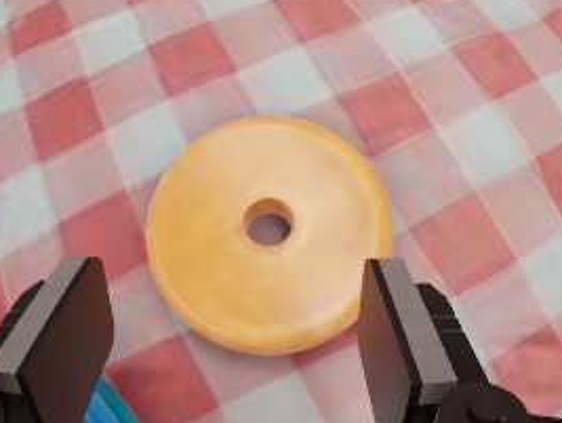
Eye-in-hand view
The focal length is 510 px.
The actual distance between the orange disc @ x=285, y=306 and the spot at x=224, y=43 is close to 12.1cm.
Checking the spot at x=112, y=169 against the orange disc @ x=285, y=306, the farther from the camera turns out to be the spot at x=112, y=169.
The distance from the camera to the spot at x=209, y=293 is 16.3cm.
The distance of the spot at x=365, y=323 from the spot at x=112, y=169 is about 13.6cm.
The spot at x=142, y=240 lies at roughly 18.6cm from the camera.
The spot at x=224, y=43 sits 21.6cm from the camera.
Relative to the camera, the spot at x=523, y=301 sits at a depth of 17.6cm.
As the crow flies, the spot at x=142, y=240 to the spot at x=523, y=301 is 14.6cm.
